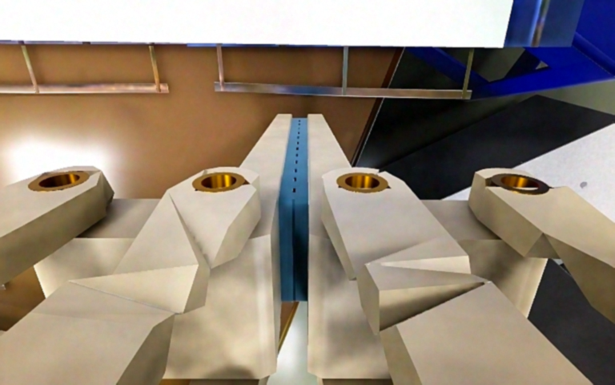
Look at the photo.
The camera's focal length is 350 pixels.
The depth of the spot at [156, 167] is twelve centimetres.
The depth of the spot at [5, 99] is eleven centimetres.
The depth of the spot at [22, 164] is twelve centimetres.
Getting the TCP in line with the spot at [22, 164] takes nine centimetres to the left and one centimetre down.
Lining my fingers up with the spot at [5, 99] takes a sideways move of nine centimetres to the left.
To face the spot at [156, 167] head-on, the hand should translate five centimetres to the left and one centimetre down.
